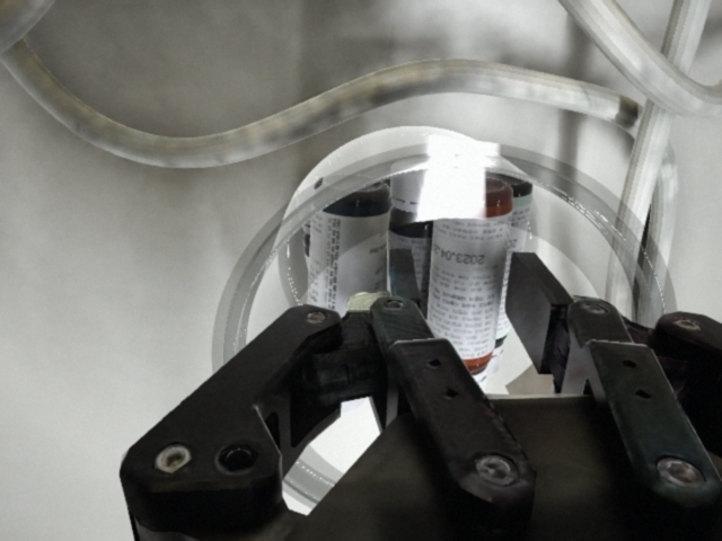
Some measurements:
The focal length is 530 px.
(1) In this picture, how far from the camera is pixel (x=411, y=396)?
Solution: I'd estimate 9.3 centimeters.
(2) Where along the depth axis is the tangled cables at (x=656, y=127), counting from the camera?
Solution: Its depth is about 14.9 centimeters.
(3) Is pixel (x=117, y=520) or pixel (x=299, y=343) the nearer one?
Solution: Pixel (x=299, y=343) is nearer.
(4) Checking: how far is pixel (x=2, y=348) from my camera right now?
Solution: Pixel (x=2, y=348) sits about 22.3 centimeters away.
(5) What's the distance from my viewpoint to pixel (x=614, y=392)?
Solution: 9.0 centimeters or so.
